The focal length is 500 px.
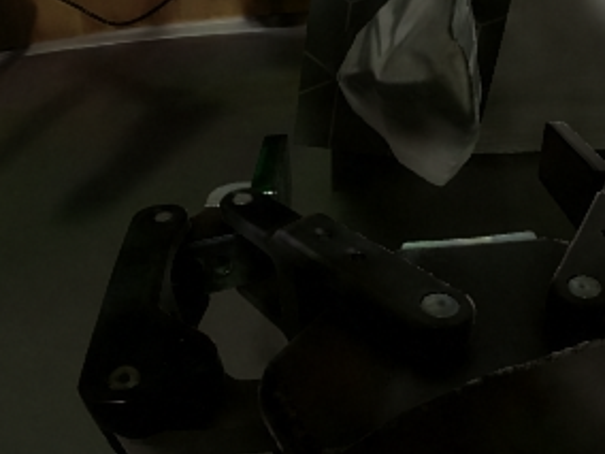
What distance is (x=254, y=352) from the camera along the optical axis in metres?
0.275

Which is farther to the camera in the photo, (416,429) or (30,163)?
(30,163)

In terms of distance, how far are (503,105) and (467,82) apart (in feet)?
0.808

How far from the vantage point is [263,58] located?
776mm

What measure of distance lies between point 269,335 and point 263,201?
18.4 cm

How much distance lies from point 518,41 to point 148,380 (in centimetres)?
41.2

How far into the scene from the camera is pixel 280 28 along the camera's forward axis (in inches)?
38.08

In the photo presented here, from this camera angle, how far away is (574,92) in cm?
40.2

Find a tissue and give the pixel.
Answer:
[401, 62]

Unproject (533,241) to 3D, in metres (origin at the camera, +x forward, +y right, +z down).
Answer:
(0.097, 0.048, 0.004)

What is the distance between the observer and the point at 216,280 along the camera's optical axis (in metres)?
0.120

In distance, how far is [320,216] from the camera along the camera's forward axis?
0.329 ft

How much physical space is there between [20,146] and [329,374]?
0.599 meters

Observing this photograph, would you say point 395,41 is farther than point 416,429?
Yes

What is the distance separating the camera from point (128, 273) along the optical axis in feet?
0.312

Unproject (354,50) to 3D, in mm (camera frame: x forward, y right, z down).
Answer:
(259, 28, -95)

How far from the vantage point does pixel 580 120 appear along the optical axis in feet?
1.367
